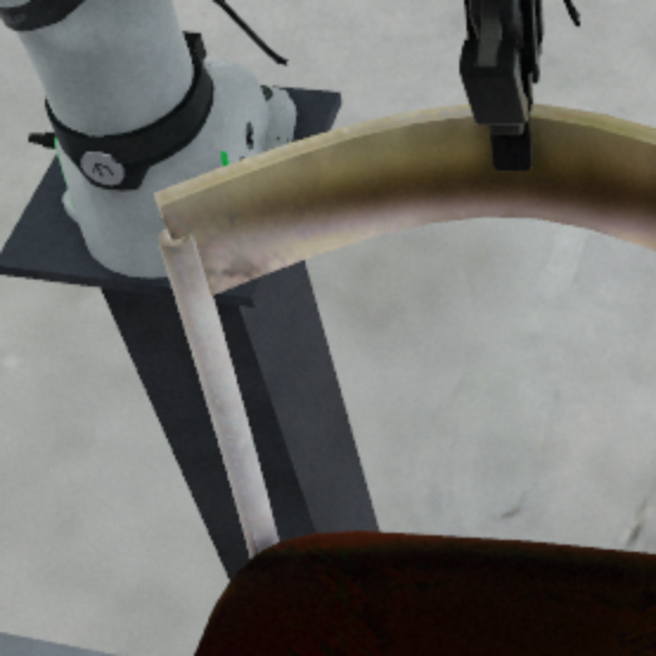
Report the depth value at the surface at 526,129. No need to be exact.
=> Approximately 0.8m.
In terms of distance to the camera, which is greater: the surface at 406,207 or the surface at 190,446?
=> The surface at 190,446.
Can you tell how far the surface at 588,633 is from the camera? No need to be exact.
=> Approximately 0.9m.
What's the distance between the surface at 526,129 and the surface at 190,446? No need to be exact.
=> Approximately 0.8m.
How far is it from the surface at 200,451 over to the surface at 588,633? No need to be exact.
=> Approximately 0.7m.
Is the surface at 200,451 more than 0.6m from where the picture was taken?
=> Yes.
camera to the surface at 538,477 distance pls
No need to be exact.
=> Approximately 2.4m.
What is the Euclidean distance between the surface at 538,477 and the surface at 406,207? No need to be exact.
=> Approximately 1.5m.
